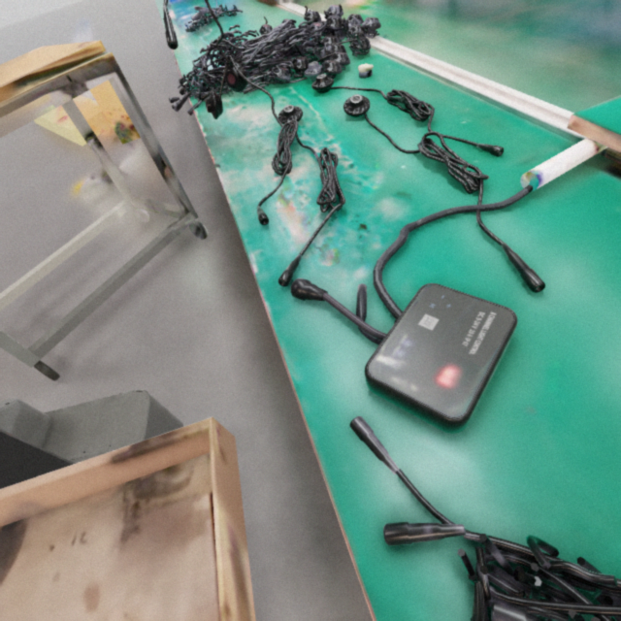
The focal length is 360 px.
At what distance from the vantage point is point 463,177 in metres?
0.388

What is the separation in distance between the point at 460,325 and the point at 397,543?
0.148 meters

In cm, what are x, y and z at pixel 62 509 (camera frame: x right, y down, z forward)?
(-26.5, 21.3, 38.9)

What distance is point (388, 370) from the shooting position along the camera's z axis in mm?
254

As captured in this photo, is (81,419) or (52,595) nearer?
(52,595)

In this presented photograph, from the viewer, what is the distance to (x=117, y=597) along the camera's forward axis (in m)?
0.327

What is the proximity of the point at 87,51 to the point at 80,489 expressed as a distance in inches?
56.27

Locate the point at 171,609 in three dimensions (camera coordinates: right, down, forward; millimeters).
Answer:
(-120, 257, 313)

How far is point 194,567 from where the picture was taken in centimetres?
33.1

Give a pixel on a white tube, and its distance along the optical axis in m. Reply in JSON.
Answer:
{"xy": [579, 151], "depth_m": 0.362}

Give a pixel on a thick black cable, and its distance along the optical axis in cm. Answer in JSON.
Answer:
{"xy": [515, 198], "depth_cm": 35.6}

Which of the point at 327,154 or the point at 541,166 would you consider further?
the point at 327,154

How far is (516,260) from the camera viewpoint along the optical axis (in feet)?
1.003

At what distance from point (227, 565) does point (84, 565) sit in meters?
0.165

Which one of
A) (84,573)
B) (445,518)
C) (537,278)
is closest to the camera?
(445,518)

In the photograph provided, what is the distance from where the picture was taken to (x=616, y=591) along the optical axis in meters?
0.163

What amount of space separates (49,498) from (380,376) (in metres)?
0.373

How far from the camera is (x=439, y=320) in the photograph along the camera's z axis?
27.2cm

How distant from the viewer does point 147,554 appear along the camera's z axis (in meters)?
0.345

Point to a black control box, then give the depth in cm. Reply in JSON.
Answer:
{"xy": [441, 390], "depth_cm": 23.7}
